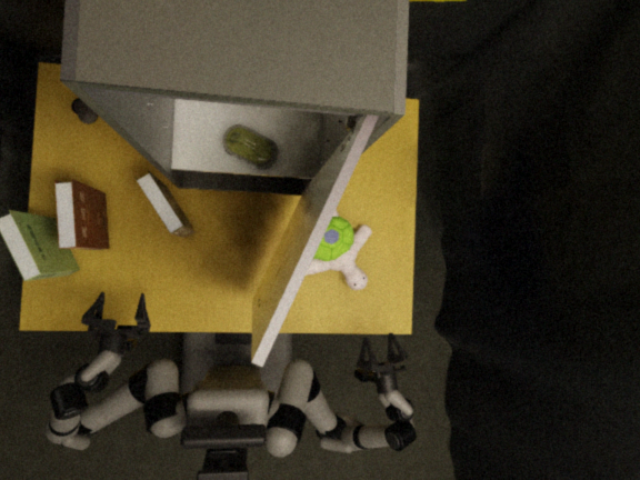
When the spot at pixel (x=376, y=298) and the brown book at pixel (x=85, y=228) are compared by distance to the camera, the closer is the brown book at pixel (x=85, y=228).
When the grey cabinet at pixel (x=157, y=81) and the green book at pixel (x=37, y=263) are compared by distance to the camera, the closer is the grey cabinet.
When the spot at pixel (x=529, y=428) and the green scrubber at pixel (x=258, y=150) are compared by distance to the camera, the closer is the green scrubber at pixel (x=258, y=150).
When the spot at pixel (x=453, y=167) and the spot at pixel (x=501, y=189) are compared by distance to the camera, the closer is the spot at pixel (x=501, y=189).
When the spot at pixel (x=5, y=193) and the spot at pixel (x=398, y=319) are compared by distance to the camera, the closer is the spot at pixel (x=398, y=319).
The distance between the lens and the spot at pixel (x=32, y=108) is 1.78 m.
